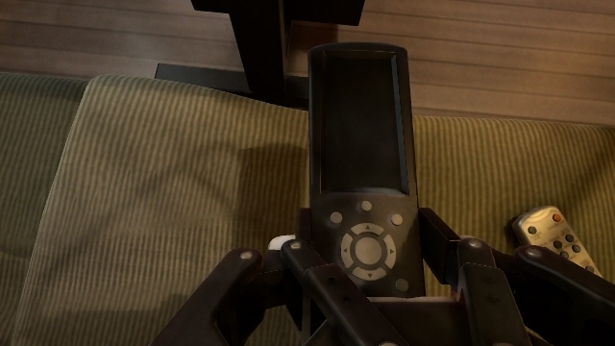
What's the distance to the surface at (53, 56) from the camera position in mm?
Roughly 915 mm
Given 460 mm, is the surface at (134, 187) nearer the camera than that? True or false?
True
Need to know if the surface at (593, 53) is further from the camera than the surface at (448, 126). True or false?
True
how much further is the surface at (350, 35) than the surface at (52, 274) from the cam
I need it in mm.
Roughly 683 mm
